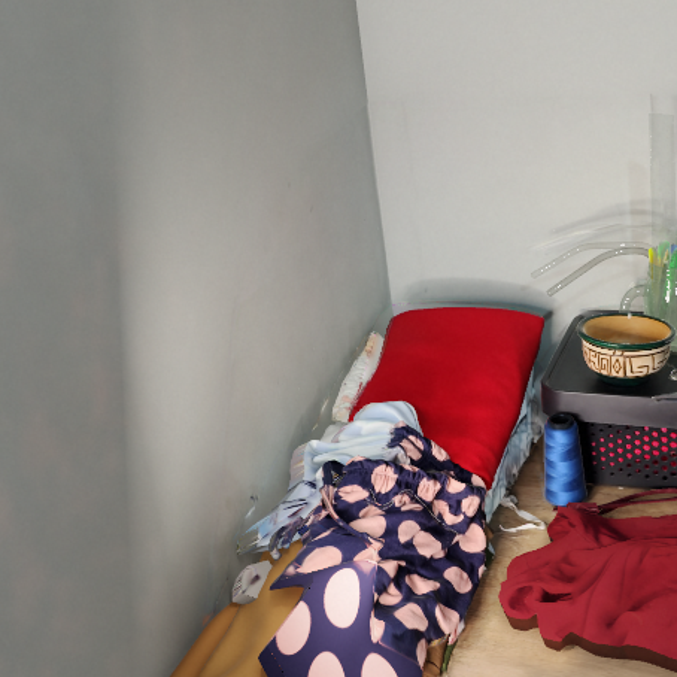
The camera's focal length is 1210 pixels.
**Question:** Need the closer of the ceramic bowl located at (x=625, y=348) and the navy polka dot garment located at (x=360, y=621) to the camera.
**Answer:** navy polka dot garment

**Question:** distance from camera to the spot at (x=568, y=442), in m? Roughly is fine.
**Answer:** 1.5

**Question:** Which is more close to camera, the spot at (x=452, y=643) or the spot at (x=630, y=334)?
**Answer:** spot at (x=452, y=643)

